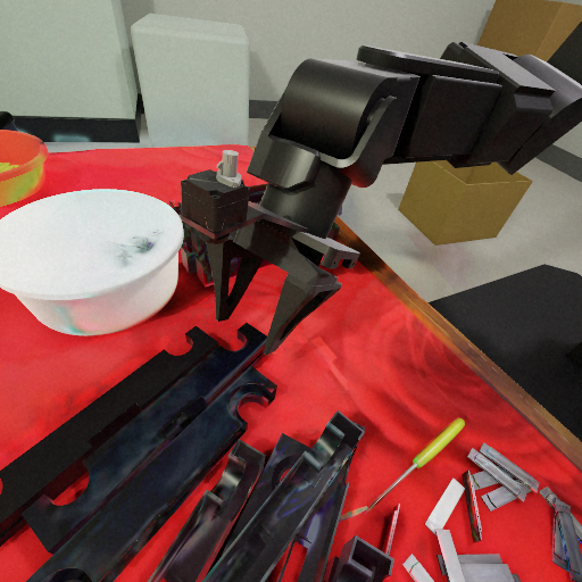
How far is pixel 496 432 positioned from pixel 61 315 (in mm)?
382

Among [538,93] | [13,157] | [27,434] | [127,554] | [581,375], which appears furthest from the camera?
[581,375]

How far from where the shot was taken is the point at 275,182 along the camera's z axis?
21.4 centimetres

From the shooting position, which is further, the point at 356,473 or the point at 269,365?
the point at 269,365

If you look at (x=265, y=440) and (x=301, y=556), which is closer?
(x=301, y=556)

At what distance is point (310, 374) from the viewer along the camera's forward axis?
0.300 meters

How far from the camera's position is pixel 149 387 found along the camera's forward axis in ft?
0.819

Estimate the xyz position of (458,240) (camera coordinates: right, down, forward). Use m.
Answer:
(0.744, -0.224, 1.444)

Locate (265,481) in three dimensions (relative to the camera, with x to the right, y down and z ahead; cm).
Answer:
(-1.7, 12.4, 21.2)

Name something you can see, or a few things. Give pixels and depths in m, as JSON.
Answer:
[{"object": "black plastic housing", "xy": [64, 443], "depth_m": 0.215}, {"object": "flat rectangular strip", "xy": [454, 485], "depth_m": 0.242}, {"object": "piled housing", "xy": [283, 516], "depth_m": 0.192}]

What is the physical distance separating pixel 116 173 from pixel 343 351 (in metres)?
0.468

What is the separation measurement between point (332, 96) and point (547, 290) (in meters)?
0.922

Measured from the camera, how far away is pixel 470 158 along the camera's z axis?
338 millimetres

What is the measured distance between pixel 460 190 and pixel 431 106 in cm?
115.1

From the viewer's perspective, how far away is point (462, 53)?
320mm

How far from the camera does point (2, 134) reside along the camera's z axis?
0.486 meters

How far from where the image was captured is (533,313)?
777 millimetres

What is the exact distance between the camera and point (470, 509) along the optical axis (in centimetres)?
23.1
